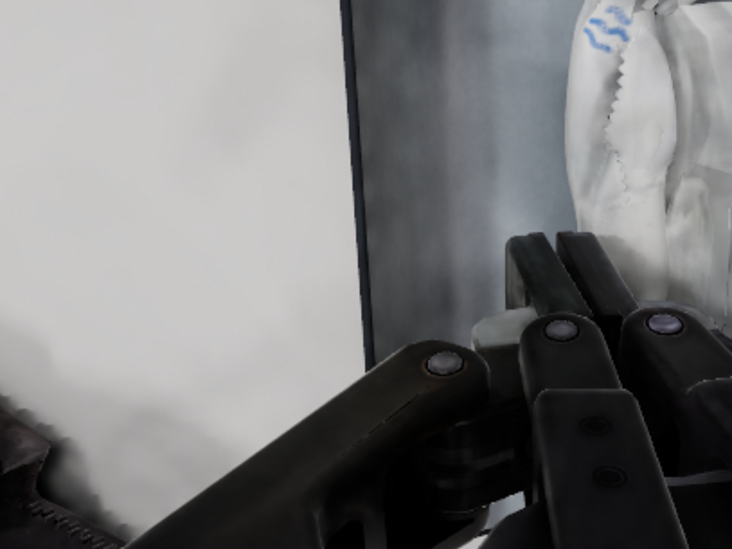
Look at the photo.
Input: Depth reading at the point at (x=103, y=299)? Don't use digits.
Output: Twenty-eight centimetres
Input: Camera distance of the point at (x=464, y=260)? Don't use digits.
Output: Twenty centimetres
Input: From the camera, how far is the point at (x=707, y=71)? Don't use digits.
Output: Sixteen centimetres
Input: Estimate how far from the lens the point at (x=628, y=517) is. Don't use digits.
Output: Eight centimetres
